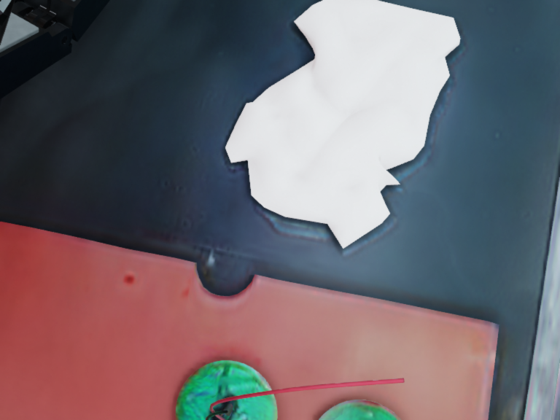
Checking: how far is the spot at pixel x=310, y=132 from the green disc near x=241, y=386 (centimetres)? -> 15
dist the spot at pixel x=87, y=323 to the white cloth near x=352, y=133 (centimetres)? -> 20
Is the white cloth near x=352, y=133 less than 10cm out from the lens? Yes or no? -> No.
How far does the camera sit from the spot at pixel x=310, y=132 (centimetres)? -> 34
How far away from the viewer does the green disc near x=241, y=386 sit (centimetres)? -> 33
